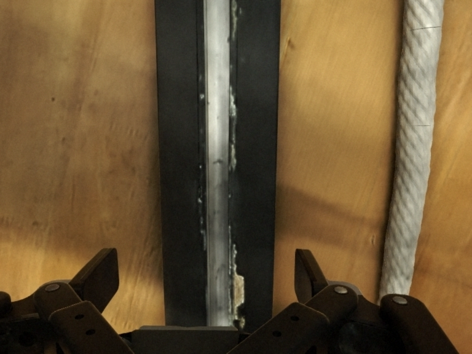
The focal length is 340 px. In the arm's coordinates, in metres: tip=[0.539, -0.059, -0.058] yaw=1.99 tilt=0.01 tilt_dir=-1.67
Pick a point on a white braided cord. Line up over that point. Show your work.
White braided cord: pixel (409, 169)
Where the gripper would land: (213, 232)
Gap right in the picture ≈ 0.115 m
Gap up in the picture ≈ 0.043 m
Picture right, in the arm's axes = (cos(yaw), sin(yaw)) = (cos(1.99), sin(1.99)) = (-0.407, 0.913)
Picture up, in the arm's axes = (-sin(yaw), cos(yaw)) = (-0.913, -0.407)
Move = gap right × picture right + gap up × picture up = 0.115 × (-0.407, 0.913) + 0.043 × (-0.913, -0.407) = (-0.086, 0.087) m
Goal = tip + move = (0.539, -0.059) + (-0.086, 0.087) = (0.453, 0.028) m
Distance to move = √((-0.086)² + 0.087²) = 0.122 m
Lined up to begin with (within 0.02 m)? 0.122 ≥ 0.02, so no
